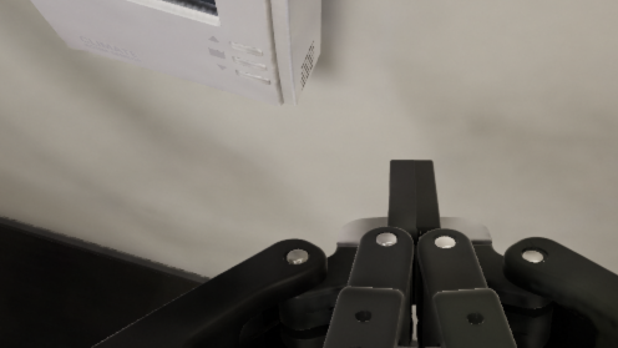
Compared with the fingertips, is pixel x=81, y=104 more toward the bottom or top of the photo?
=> top
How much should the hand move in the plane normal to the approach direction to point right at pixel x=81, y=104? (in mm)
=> 178 mm left; 52 mm down
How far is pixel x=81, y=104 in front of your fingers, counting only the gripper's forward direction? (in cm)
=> 19 cm
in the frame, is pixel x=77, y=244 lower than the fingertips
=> yes
